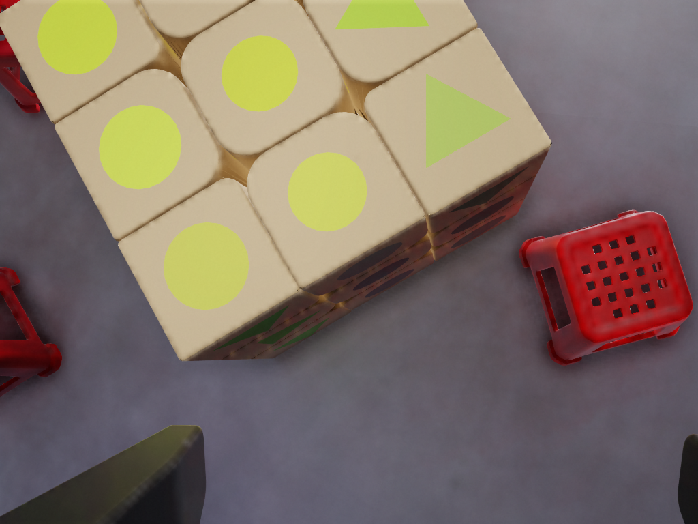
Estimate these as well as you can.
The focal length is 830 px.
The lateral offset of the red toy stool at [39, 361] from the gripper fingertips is 0.11 metres left.
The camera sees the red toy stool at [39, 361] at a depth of 0.26 metres.
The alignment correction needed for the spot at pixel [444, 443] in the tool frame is 0.01 metres right and 0.06 metres down.
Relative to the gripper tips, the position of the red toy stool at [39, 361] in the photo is higher.
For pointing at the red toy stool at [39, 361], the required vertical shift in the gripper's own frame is down.
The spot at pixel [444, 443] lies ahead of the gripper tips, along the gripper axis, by 0.13 metres.
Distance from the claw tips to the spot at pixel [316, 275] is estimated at 0.07 metres.
